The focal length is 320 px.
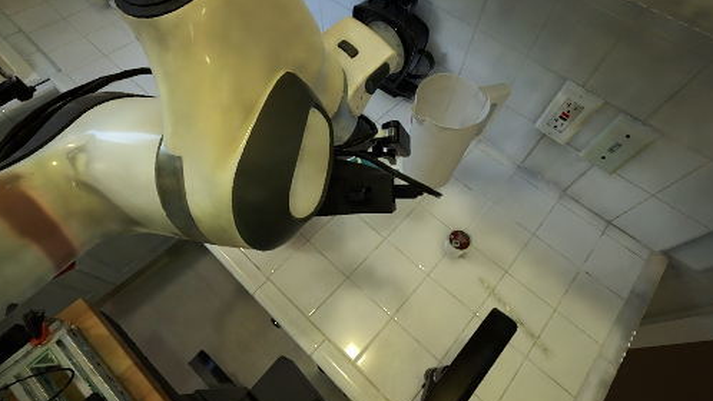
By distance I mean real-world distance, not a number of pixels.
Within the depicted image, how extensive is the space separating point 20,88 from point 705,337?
1541 millimetres

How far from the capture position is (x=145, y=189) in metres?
0.185

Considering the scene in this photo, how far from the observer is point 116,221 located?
215mm

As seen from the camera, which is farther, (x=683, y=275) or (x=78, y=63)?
(x=78, y=63)

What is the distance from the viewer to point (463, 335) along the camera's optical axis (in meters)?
0.558

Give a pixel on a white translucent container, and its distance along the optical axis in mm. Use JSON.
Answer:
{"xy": [444, 109], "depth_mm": 661}

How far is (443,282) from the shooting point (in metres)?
0.607

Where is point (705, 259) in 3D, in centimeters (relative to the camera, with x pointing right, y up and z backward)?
(67.9, -11.7, -59.1)

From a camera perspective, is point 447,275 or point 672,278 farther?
point 672,278

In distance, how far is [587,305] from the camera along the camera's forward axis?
1.927 ft

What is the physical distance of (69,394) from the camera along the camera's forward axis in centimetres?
60.9

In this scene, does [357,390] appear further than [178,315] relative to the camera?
No

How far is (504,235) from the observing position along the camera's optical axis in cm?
65.9

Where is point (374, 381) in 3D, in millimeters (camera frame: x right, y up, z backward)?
(32, -308, -521)

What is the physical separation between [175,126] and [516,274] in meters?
0.636

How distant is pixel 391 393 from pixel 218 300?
1.211m

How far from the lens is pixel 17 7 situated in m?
1.001

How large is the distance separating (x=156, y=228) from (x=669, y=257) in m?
0.898
